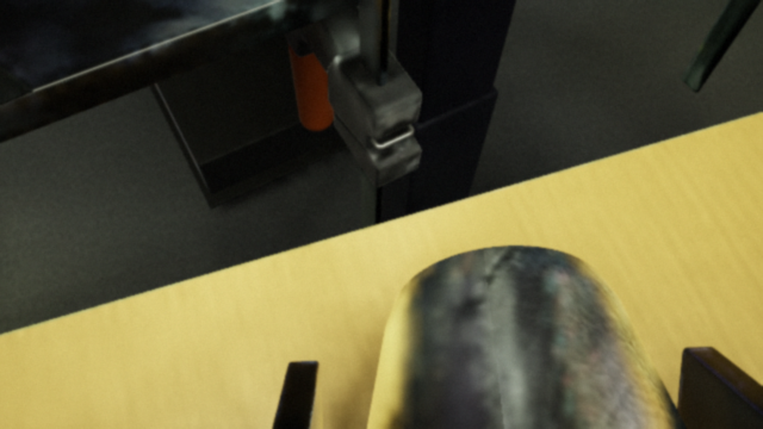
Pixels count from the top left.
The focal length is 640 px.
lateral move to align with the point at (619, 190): Right 2.3 in.
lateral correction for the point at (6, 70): Left.
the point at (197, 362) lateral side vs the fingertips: Left.
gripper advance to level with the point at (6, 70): 2.3 in.
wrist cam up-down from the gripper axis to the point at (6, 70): Up 3.0 in.
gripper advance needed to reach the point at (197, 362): 1.1 in.
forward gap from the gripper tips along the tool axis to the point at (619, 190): 2.6 in.
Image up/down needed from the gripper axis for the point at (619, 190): Up.
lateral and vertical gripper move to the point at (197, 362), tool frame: Left 3.3 in, down 0.4 in.
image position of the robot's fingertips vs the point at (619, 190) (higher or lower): Lower.
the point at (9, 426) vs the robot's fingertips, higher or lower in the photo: Lower.
